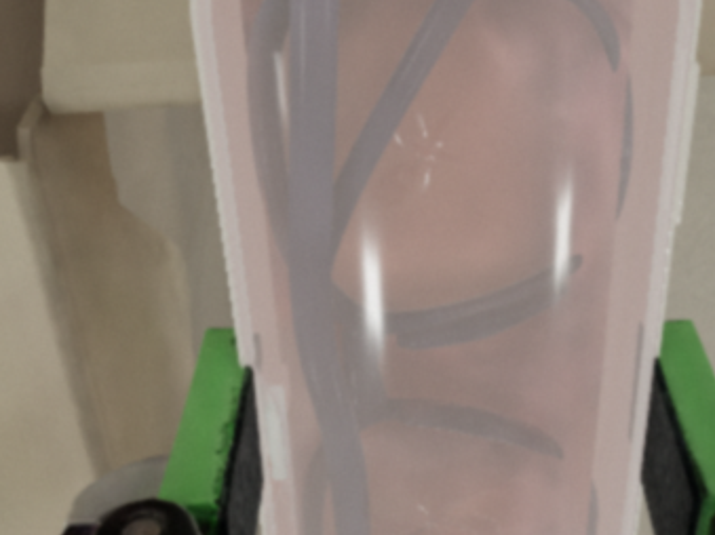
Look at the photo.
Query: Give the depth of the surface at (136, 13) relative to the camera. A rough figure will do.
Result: 0.20 m
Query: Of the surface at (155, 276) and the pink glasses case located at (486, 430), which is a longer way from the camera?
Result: the surface at (155, 276)
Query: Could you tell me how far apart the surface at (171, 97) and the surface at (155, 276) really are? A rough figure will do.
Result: 0.09 m
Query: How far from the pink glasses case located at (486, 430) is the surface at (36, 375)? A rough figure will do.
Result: 0.13 m
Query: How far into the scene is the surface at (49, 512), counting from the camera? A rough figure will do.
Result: 0.25 m
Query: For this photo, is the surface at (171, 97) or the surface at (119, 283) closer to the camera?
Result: the surface at (171, 97)
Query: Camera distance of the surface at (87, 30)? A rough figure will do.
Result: 0.20 m
